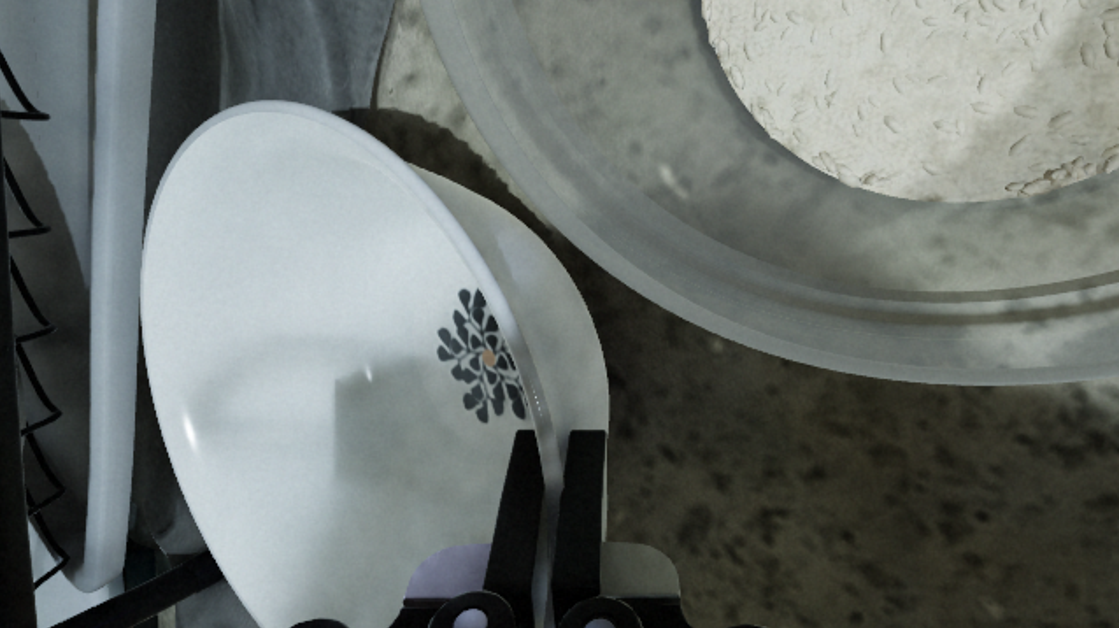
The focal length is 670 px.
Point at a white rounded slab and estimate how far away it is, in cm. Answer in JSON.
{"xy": [797, 93], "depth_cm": 13.6}
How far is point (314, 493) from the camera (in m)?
0.206
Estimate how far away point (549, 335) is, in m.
0.133
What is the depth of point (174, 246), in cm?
17.6
